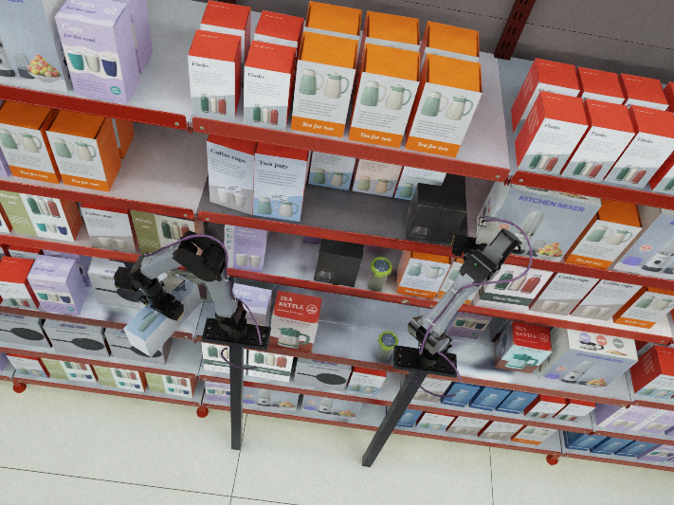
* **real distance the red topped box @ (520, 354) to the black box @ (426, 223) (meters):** 0.79
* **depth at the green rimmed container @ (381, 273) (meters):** 2.02
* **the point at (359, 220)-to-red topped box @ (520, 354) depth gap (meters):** 0.39
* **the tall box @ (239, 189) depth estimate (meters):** 1.78
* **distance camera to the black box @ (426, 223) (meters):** 1.82
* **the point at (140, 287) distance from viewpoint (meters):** 1.77
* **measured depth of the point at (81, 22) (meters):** 1.37
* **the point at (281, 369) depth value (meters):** 2.50
